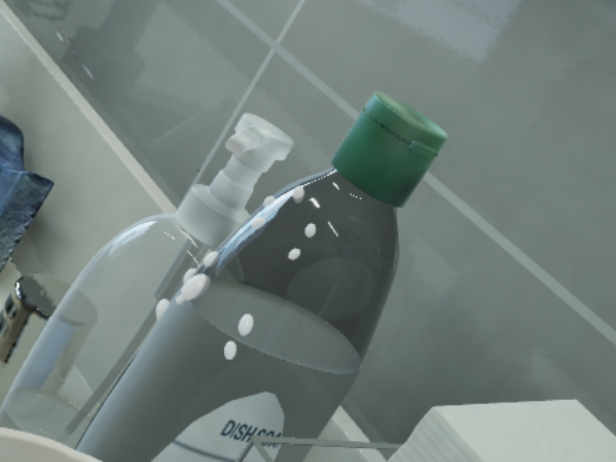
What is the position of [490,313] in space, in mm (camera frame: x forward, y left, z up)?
(407, -70, -32)

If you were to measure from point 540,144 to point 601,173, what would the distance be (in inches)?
1.13

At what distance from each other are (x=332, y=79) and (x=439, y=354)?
14.2cm

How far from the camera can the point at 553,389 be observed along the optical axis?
38.4 centimetres

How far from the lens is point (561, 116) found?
1.312 ft

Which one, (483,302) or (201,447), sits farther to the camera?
(483,302)

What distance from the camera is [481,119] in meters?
0.42

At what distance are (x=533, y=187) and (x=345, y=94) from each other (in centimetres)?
11.1

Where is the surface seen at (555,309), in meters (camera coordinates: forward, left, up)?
(0.388, -0.091, -0.029)

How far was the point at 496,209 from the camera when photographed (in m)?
0.41

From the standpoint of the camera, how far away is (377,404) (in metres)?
0.44

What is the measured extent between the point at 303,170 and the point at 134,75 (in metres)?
0.15

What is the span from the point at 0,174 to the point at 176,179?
106 millimetres

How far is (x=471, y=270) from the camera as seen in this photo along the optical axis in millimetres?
416

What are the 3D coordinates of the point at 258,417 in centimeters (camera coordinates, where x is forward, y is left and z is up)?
(37.7, 1.8, -6.6)

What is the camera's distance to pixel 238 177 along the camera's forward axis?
0.42 metres

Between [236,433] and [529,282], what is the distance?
123mm

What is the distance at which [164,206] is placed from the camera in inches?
21.12

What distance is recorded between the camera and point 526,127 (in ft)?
1.34
